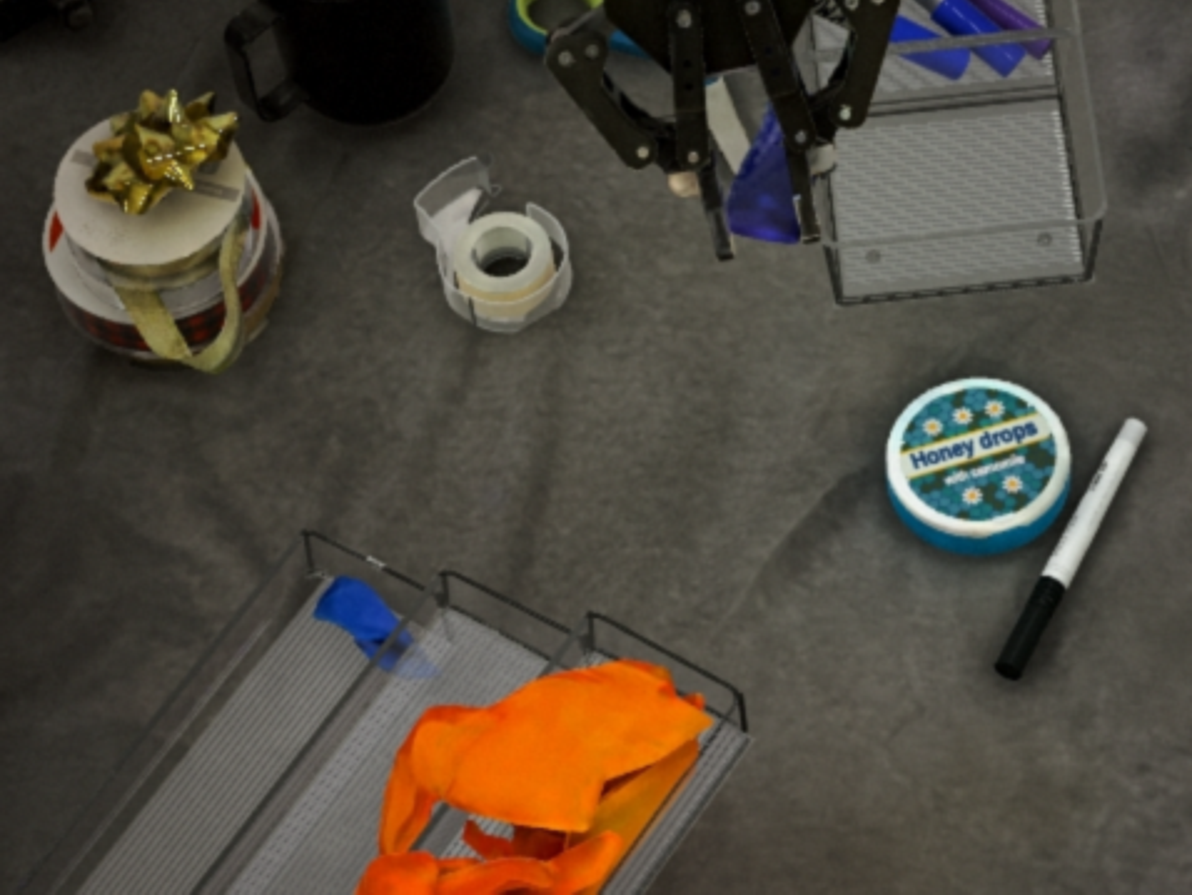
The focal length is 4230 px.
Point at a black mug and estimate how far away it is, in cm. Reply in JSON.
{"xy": [375, 41], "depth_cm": 186.0}
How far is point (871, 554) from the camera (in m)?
1.797
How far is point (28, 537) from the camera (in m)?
1.818
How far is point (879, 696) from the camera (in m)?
1.761
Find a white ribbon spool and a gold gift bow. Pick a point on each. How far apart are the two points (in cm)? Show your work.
White ribbon spool: pixel (113, 238), depth: about 179.5 cm
Gold gift bow: pixel (168, 130), depth: about 180.2 cm
Gap in the image plane: about 5.1 cm
Depth gap = 180.2 - 179.5 = 0.7 cm
Distance = sqrt(gap in the image plane^2 + depth gap^2) = sqrt(5.1^2 + 0.7^2) = 5.1 cm
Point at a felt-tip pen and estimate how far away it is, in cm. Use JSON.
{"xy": [1076, 529], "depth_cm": 178.4}
